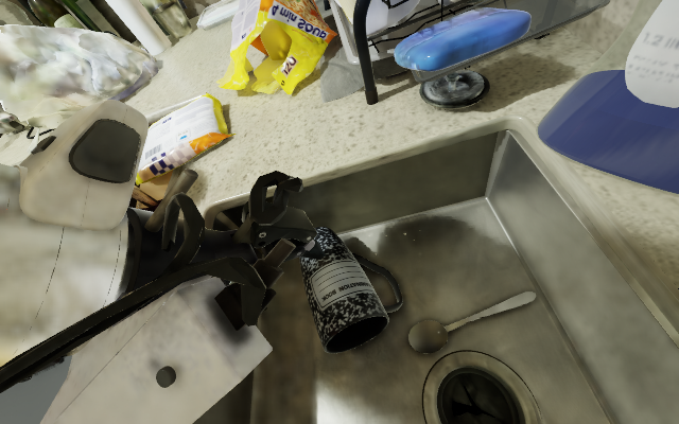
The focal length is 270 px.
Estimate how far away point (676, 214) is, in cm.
19.9
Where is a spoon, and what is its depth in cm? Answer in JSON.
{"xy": [419, 340], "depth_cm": 33.3}
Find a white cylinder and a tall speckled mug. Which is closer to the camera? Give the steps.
White cylinder: pixel (155, 36), depth ≈ 79.9 cm
Tall speckled mug: pixel (344, 292), depth ≈ 31.0 cm
Comparison: 31.0 < 79.9
Closer: tall speckled mug
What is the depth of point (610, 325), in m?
0.23
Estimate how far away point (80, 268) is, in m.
0.11
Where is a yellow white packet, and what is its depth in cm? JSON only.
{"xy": [171, 134], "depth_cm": 43.8}
